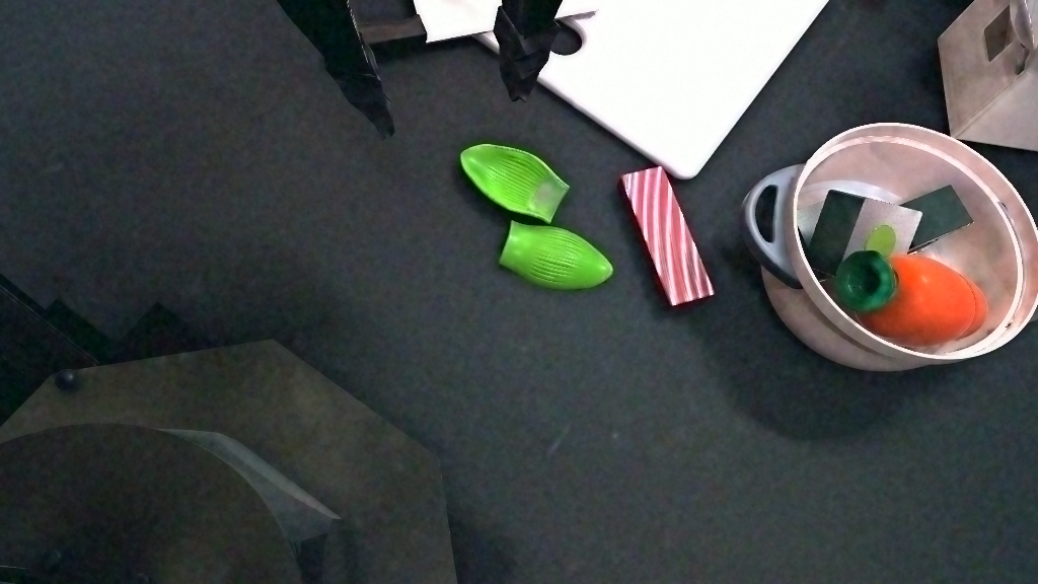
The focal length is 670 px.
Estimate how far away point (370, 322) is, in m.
0.33
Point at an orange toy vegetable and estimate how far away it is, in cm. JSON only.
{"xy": [879, 290], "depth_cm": 27.3}
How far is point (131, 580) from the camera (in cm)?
17.5
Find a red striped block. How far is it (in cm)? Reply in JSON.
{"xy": [681, 267], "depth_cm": 33.9}
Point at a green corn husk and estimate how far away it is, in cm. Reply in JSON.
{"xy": [524, 178], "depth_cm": 35.7}
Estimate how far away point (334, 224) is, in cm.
34.4
